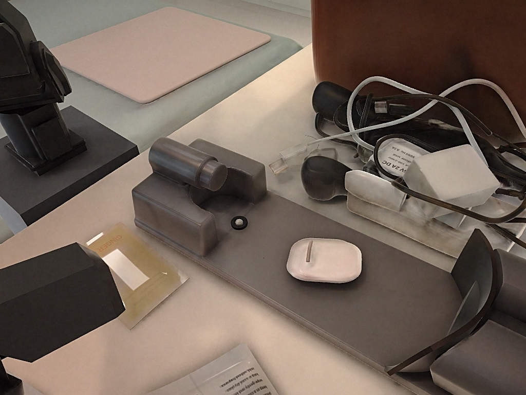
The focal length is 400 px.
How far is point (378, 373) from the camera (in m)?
0.268
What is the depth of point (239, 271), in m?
0.316
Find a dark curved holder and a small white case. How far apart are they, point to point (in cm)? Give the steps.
Dark curved holder: pixel (468, 264), depth ≈ 28.4 cm
Small white case: pixel (302, 258), depth ≈ 30.5 cm
Offset across the image ≈ 11.7 cm
Depth offset = 30.5 - 28.4 = 2.1 cm
Distance = sqrt(offset across the image^2 + depth offset^2) = sqrt(11.7^2 + 2.1^2) = 11.9 cm
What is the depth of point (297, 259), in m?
0.306
